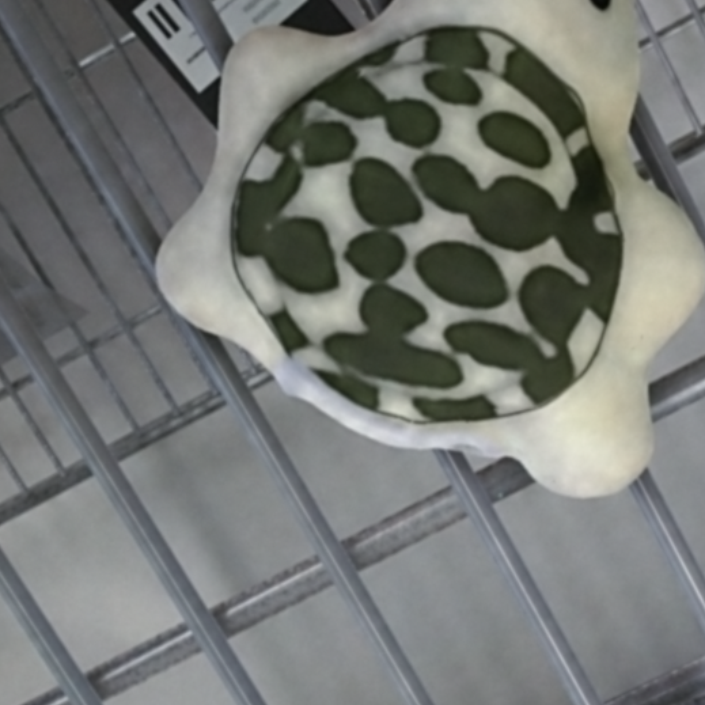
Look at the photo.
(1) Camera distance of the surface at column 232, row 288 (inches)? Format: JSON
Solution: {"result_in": 8.7}
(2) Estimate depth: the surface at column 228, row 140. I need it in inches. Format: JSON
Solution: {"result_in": 8.7}
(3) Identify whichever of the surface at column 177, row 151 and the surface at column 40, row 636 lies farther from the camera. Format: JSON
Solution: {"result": "surface at column 177, row 151"}
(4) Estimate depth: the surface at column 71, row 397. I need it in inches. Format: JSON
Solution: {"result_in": 9.7}
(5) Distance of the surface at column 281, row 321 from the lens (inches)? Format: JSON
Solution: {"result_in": 8.6}
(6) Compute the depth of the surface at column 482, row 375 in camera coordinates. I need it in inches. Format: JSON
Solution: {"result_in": 8.4}
